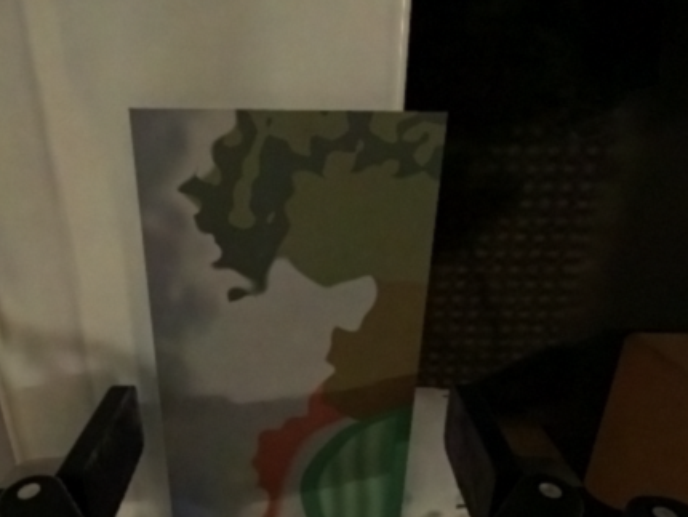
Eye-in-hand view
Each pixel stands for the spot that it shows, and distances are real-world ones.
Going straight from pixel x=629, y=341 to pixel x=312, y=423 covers 80 centimeters.
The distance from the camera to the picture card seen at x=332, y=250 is 14 centimeters.
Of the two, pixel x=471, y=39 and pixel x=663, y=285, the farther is pixel x=663, y=285.
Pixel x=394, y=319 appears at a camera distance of 14 centimeters.
